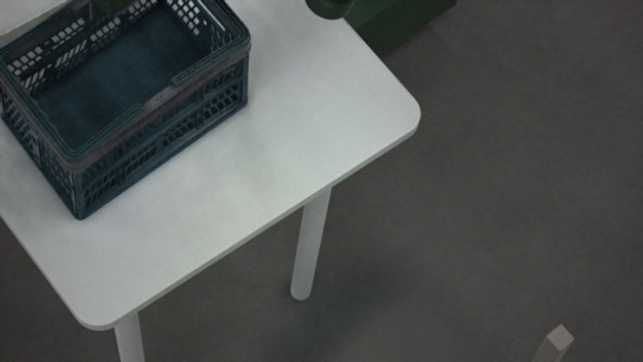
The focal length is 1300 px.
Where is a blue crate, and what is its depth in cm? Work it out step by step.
Location: (75, 140)
Edge pixels: (22, 147), (227, 4)
Apparent size = sqrt((227 - 22)**2 + (147 - 4)**2) = 250 px
Actual size ~ 35.0 cm
Depth = focal length * actual size / apparent size = 1300 * 35.0 / 250 = 182.0 cm
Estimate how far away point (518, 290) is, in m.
2.617
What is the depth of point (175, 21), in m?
1.918
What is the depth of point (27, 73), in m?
1.786
